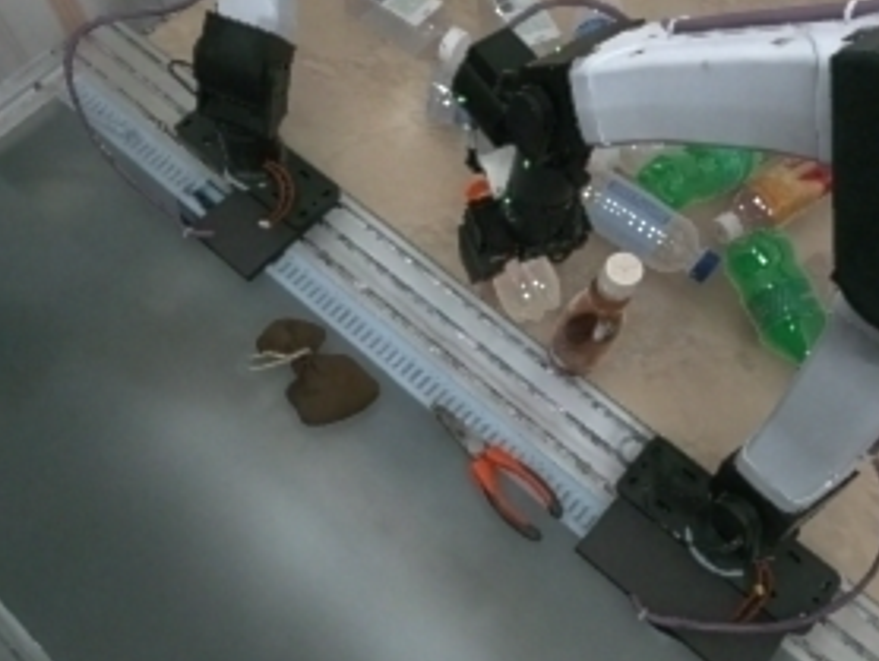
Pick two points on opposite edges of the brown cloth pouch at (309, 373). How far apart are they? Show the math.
True span ≈ 13.0 cm
Opposite edges: (265, 328), (353, 417)
Span in pixels = sqrt((353 - 265)^2 + (417 - 328)^2) = 125 px
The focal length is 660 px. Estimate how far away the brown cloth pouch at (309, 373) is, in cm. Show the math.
Depth = focal length * true span / span in pixels = 660 * 13.0 / 125 = 68.6 cm
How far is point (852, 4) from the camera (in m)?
0.274
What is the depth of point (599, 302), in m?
0.551
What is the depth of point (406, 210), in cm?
73.7
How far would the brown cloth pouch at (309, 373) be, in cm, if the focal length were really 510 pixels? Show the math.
Depth = focal length * true span / span in pixels = 510 * 13.0 / 125 = 53.0 cm
